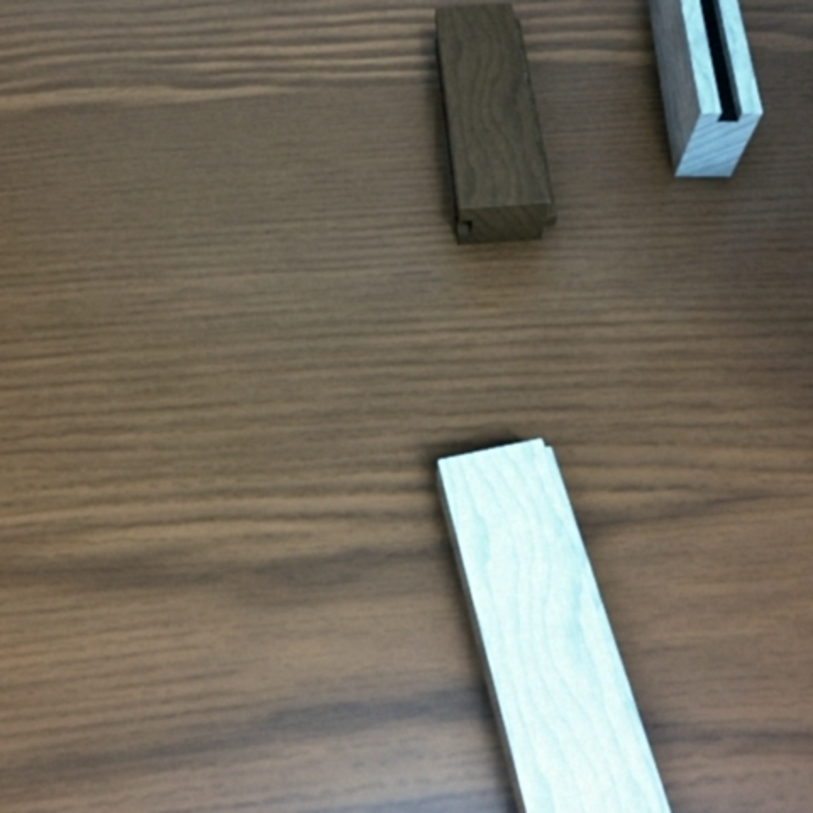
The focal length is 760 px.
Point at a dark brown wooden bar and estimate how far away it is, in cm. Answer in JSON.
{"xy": [505, 129], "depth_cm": 26.7}
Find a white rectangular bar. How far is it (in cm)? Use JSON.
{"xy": [539, 553], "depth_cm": 20.0}
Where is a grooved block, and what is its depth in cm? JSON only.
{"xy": [698, 34], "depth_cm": 26.9}
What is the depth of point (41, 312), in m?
0.266
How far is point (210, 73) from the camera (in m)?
0.315
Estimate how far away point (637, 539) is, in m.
0.222
